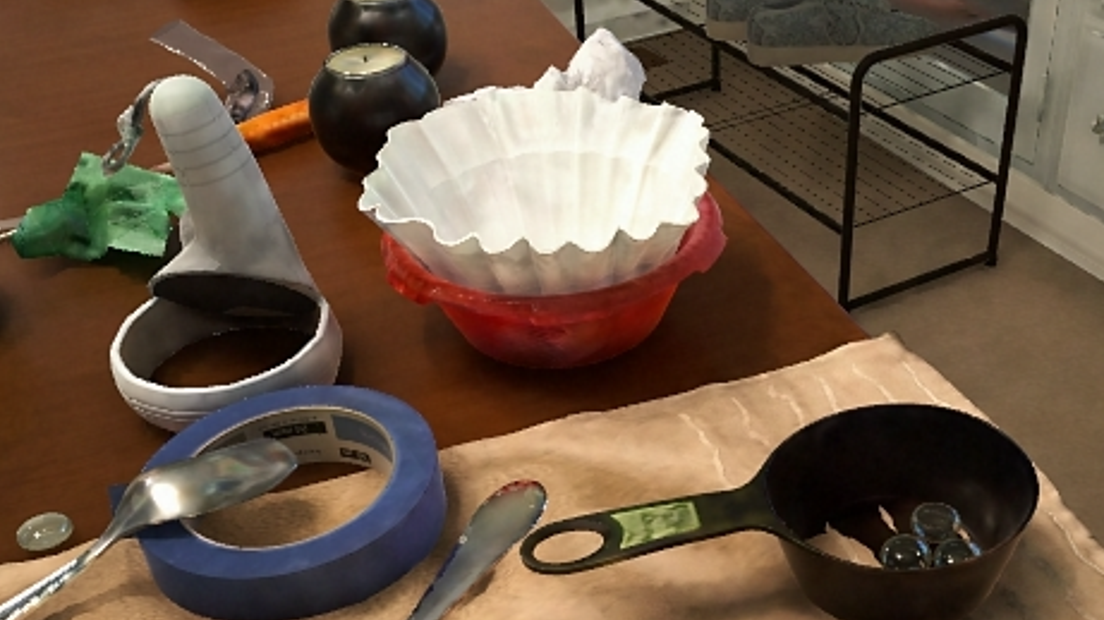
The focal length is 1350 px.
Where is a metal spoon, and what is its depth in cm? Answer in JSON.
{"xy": [199, 475], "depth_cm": 46.8}
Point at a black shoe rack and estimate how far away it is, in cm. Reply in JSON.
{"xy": [908, 46], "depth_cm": 178.7}
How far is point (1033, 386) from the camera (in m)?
1.87
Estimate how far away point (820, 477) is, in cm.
47.7
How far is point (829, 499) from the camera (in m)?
0.48
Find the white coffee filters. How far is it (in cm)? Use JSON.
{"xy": [638, 192], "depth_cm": 61.2}
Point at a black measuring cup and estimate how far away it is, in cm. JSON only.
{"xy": [848, 494], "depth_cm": 48.6}
